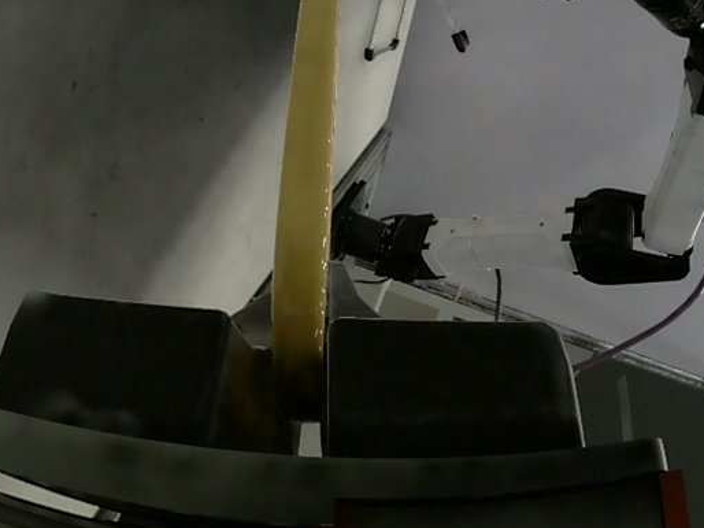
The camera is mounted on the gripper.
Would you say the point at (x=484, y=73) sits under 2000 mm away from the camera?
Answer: Yes.
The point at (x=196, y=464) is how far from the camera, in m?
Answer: 0.030 m.
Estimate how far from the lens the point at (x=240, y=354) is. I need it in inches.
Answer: 1.7 in.
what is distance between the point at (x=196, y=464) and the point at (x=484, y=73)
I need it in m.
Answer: 0.856 m.
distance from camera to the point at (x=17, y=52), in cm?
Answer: 10.3 cm.
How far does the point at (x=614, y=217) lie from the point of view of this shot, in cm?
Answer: 45.6 cm.
